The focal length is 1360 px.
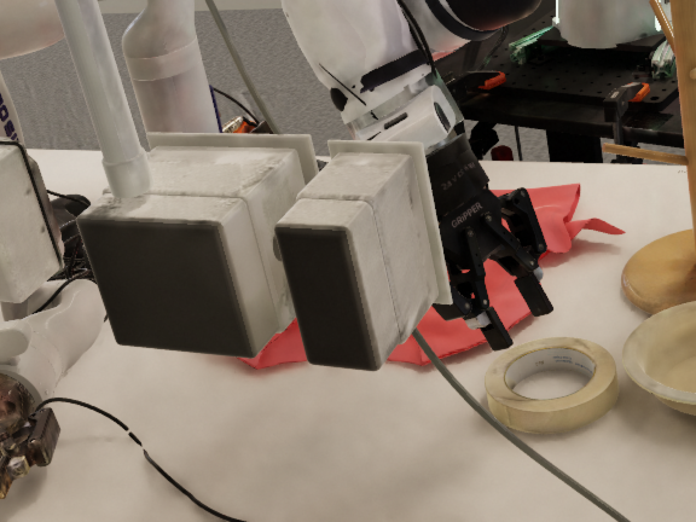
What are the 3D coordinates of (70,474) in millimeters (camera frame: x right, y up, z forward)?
(-255, -196, 1256)

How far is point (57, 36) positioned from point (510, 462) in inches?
26.44

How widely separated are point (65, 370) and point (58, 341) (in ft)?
0.143

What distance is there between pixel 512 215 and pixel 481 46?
2.721 ft

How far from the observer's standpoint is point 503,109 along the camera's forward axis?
1.748 m

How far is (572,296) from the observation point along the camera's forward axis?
1.348 m

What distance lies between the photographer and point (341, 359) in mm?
806

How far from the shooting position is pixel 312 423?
1.248 m

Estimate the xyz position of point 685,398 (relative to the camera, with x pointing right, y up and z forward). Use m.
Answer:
(0.274, -0.111, 1.103)

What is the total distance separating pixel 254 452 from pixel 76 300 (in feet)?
1.009

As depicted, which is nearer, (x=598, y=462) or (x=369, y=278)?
(x=369, y=278)

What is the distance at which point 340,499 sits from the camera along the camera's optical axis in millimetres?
1142

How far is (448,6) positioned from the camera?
109.5 centimetres

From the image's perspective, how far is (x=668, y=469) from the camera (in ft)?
3.573

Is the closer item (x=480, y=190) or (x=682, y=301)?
(x=480, y=190)

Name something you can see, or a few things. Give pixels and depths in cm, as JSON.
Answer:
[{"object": "wooden mug tree", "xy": [673, 266], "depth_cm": 133.2}, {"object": "cream tape roll", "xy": [604, 386], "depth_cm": 116.5}, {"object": "cream bowl", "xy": [684, 366], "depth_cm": 120.5}]

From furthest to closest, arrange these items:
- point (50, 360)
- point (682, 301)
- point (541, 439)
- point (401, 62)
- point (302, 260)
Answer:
point (50, 360) > point (682, 301) > point (541, 439) > point (401, 62) > point (302, 260)

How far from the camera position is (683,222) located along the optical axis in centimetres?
143.0
